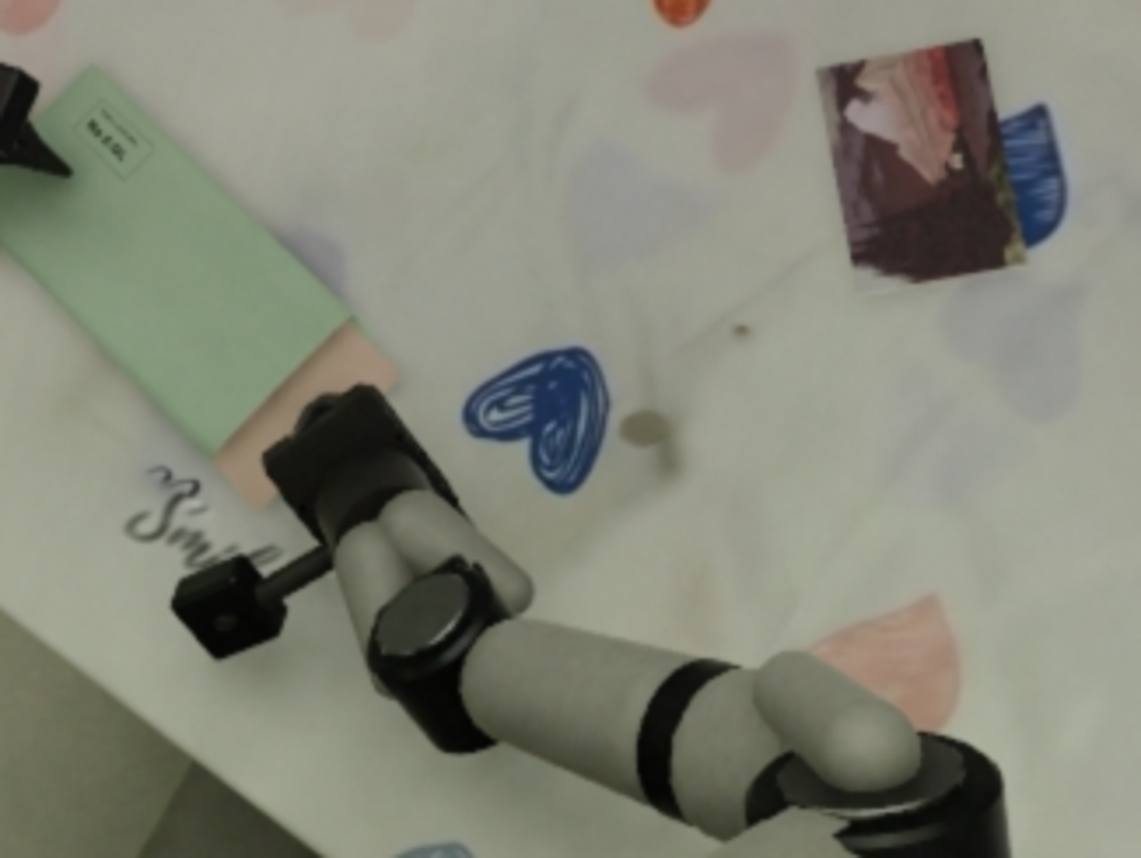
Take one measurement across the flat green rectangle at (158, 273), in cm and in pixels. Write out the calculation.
True size ≈ 10.6 cm
Edge pixels: (93, 339), (232, 200)
Apparent size = √((232 - 93)² + (339 - 200)²) = 197 px
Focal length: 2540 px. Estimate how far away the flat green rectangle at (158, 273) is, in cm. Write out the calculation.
Depth = focal length · true size / apparent size = 2540 · 10.6 / 197 = 136.7 cm
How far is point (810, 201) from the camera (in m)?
1.343
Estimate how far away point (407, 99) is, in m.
1.393
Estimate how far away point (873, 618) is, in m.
1.280
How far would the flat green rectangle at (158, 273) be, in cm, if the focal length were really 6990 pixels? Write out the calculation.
Depth = focal length · true size / apparent size = 6990 · 10.6 / 197 = 376.1 cm
